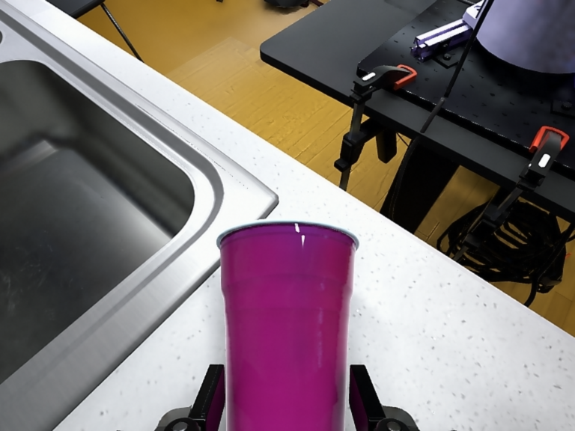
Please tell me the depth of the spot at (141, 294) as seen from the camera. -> approx. 23.6 centimeters
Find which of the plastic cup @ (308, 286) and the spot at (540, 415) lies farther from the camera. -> the spot at (540, 415)
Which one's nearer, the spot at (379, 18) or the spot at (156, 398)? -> the spot at (156, 398)
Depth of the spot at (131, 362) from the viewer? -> approx. 21.7 centimeters
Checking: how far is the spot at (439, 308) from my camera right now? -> approx. 23.7 centimeters
